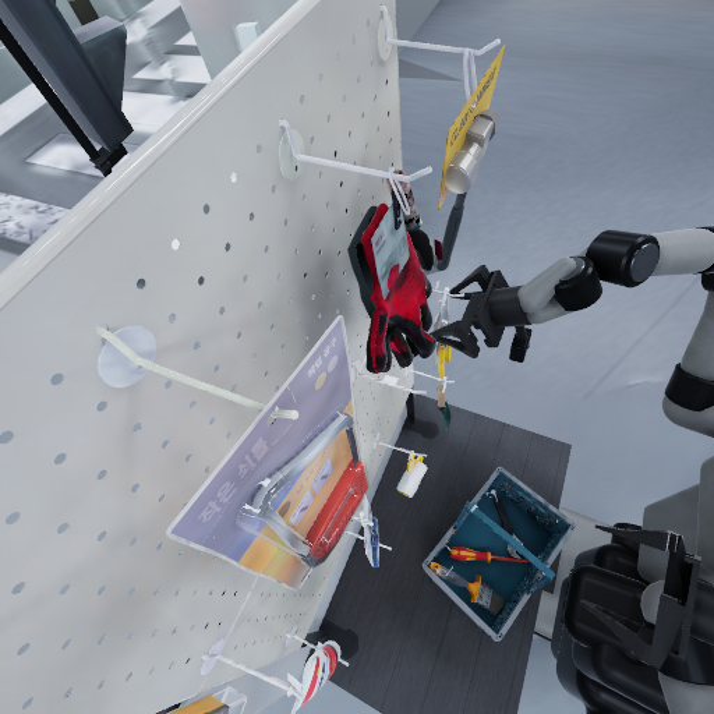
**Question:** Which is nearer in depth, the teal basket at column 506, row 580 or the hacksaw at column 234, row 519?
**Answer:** hacksaw

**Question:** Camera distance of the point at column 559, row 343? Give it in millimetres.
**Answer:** 2232

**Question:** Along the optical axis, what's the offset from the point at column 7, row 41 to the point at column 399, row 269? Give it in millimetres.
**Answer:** -791

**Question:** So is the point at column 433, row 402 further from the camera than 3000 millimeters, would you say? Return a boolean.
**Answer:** false

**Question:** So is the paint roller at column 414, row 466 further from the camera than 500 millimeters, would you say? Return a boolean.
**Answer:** true

